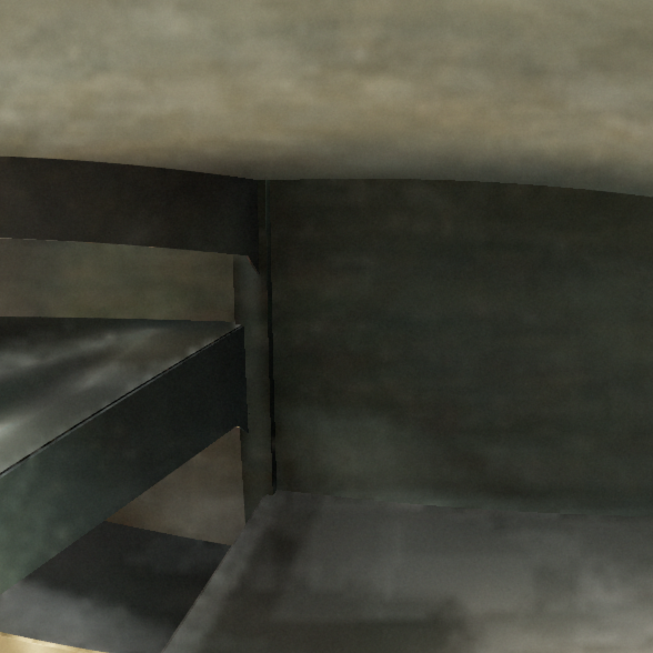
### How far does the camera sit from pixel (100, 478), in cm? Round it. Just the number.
27

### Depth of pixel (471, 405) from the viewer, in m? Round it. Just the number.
0.47

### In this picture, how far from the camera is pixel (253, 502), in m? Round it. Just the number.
0.52

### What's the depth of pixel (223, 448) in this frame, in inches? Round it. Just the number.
21

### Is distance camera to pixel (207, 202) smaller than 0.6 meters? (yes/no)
yes

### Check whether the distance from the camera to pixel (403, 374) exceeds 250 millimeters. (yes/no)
yes

